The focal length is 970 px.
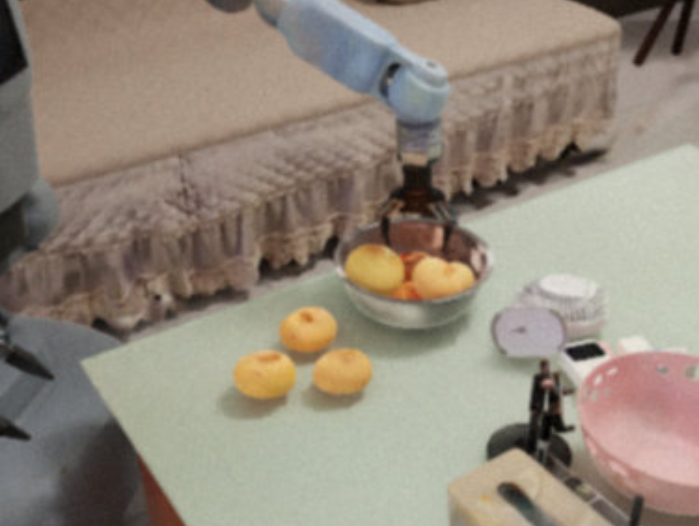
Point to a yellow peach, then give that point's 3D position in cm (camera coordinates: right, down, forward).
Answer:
[248, 379], at (-14.6, 16.9, 140.6)

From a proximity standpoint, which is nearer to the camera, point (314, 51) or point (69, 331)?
point (314, 51)

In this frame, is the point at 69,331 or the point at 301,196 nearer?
the point at 69,331

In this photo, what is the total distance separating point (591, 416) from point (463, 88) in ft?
4.353

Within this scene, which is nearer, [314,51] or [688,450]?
[688,450]

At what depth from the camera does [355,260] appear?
1570 mm

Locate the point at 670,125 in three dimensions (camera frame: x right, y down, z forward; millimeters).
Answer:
(1058, -452, 3179)

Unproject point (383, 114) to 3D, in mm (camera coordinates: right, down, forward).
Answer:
(82, -363, 2366)

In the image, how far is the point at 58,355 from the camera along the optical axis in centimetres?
174.8

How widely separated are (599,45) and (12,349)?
2.009 metres

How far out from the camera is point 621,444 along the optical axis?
132.5cm

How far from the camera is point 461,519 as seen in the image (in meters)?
1.138

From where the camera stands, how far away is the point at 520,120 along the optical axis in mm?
2640

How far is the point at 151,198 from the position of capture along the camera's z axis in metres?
2.115

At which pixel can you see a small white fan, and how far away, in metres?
[534, 321], 1.477 metres

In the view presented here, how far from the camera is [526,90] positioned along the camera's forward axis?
8.522 feet

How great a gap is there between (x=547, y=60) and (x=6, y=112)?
1662 millimetres

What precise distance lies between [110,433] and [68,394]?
0.357 feet

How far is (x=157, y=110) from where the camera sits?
219.2cm
